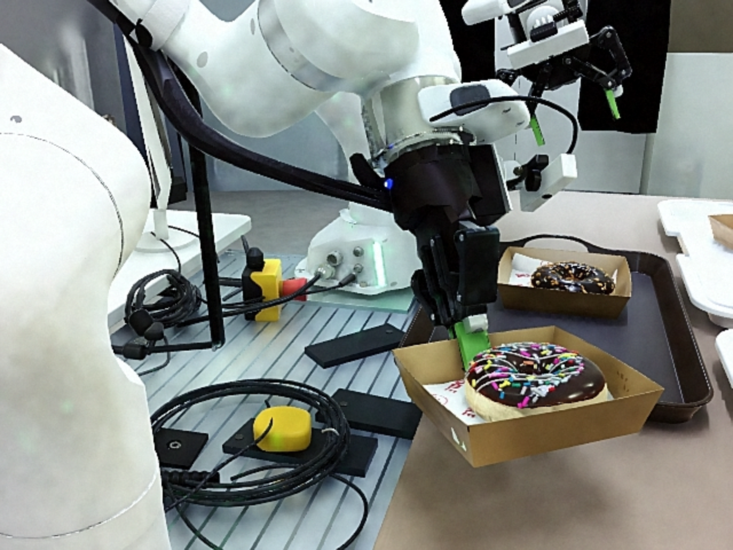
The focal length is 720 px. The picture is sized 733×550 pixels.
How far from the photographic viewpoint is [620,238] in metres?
1.074

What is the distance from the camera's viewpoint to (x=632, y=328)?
0.774 m

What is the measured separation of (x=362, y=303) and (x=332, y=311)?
50 millimetres

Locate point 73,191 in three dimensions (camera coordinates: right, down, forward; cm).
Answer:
(-14.7, -4.2, 36.4)

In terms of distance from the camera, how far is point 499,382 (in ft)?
1.582

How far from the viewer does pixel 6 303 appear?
11.77 inches

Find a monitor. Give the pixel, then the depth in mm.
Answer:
(174, 240), 1352 mm

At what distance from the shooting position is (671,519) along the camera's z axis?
499mm

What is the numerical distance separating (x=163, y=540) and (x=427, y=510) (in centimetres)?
18.2

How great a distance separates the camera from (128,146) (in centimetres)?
47.7

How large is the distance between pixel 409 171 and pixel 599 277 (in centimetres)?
35.2

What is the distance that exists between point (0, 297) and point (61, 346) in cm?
4.4

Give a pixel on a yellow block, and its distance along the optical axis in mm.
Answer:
(286,435), 777 mm

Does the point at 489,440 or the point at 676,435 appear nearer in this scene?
the point at 489,440

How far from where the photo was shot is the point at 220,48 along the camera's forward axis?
22.83 inches

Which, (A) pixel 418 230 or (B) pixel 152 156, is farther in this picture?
(B) pixel 152 156

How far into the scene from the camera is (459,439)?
1.472 ft

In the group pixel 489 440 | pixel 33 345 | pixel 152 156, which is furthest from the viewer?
pixel 152 156

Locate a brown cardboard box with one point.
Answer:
(623, 379)

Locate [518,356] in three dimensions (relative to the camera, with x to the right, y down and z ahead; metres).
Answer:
(0.109, 0.059, 0.522)
